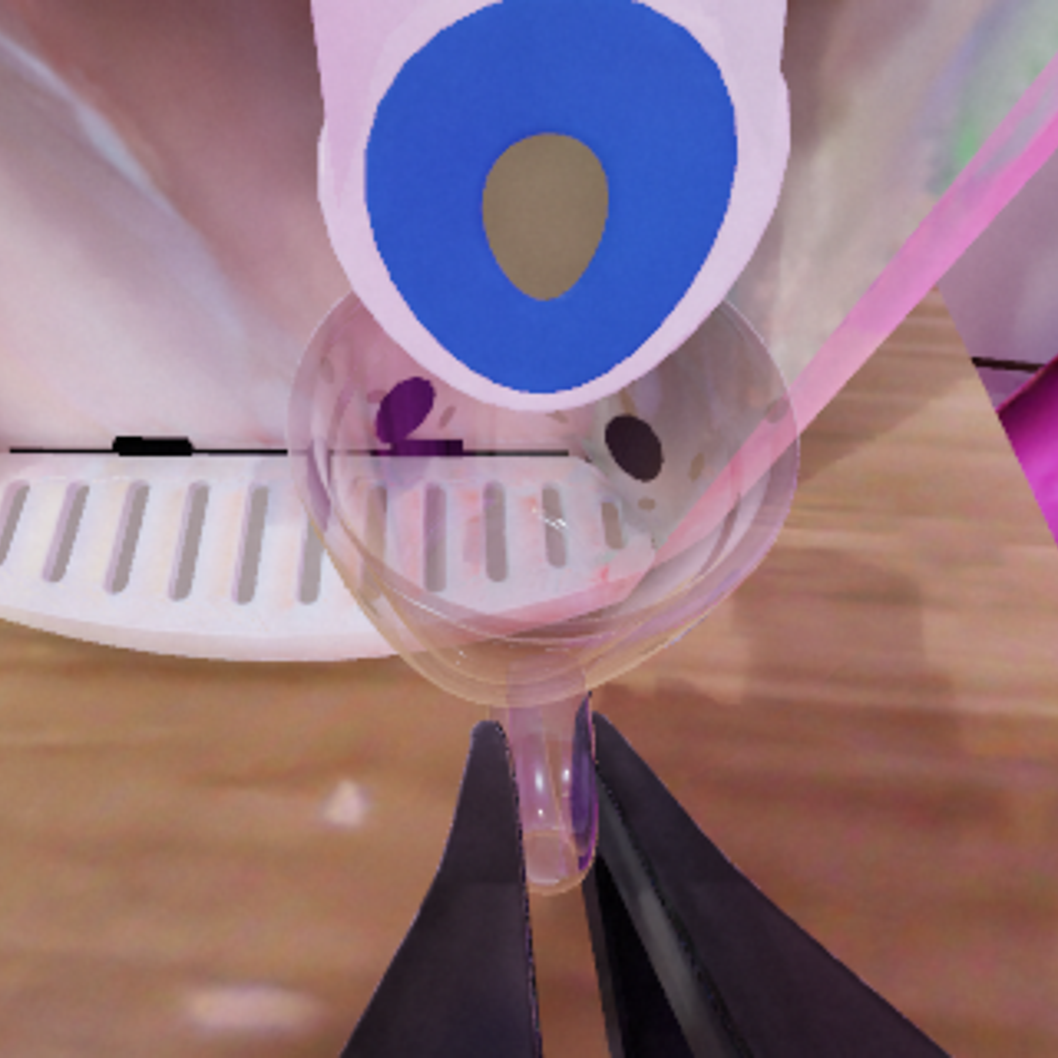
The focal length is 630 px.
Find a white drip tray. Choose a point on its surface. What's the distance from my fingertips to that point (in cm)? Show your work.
Where the fingertips would meet: pixel (537, 744), depth ≈ 9.8 cm
White drip tray: pixel (67, 550), depth ≈ 18.2 cm
Ahead = object depth - fingertip depth = 18.2 - 9.8 = 8.4 cm
Right of the fingertips ≈ -12.4 cm
Down from the fingertips ≈ -2.7 cm
Distance = sqrt(ahead^2 + right^2 + down^2) = sqrt(8.4^2 + (-12.4)^2 + (-2.7)^2) = 15.2 cm
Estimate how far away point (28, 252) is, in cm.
12.7
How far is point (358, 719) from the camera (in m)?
0.179
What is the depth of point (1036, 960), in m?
0.156
